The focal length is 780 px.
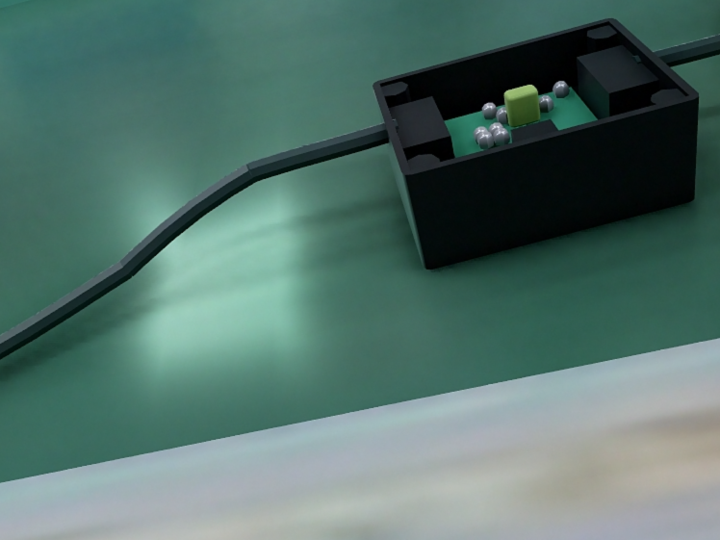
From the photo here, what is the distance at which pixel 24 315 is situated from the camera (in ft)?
0.692

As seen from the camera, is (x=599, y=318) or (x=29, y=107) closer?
(x=599, y=318)

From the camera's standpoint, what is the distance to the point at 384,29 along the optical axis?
0.307 m

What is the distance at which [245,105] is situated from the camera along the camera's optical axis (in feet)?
0.925

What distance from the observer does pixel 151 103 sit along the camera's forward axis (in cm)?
30.3

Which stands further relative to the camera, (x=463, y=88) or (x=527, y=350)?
(x=463, y=88)

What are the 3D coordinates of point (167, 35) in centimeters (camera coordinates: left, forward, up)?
(8.9, 36.0, 10.8)

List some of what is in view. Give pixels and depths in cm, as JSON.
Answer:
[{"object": "black control box", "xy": [466, 126], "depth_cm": 20.5}]

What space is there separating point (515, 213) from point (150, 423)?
93 millimetres

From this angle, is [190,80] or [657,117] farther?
[190,80]

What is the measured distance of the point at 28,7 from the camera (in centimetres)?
45.3

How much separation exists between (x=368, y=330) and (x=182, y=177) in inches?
4.13

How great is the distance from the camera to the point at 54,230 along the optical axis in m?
0.243

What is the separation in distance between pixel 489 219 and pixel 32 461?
113 mm

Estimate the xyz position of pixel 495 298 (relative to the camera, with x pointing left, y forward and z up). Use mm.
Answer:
(-30, 174, -6)

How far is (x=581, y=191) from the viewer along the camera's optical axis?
177 millimetres

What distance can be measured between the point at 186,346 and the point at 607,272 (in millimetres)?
98

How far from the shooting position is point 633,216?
184mm
